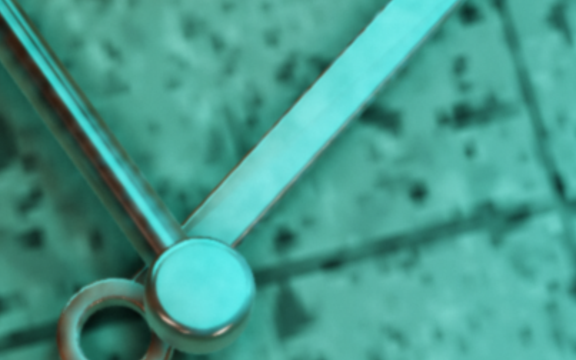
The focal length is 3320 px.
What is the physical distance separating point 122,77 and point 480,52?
8.8cm

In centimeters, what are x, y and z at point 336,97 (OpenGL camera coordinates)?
(1.2, 2.0, -80.3)

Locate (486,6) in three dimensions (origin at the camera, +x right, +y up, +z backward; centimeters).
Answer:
(4.9, 4.3, -81.6)

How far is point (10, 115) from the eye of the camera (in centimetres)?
80.8

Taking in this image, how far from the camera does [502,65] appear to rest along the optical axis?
812 mm

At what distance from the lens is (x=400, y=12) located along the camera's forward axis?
31.86 inches

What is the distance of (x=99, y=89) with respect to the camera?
0.810 metres

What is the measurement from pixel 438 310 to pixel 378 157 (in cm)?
4.1

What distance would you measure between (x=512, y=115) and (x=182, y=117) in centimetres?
8.0

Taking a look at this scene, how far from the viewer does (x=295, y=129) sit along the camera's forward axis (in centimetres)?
80.0

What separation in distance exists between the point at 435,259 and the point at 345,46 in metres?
0.058

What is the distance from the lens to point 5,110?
2.653 feet

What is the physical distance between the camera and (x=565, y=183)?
80.3cm

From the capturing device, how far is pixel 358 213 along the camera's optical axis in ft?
2.628

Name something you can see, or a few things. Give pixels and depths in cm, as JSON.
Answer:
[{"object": "ratchet", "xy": [210, 276], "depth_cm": 77.5}, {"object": "spanner", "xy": [428, 9], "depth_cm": 80.9}]
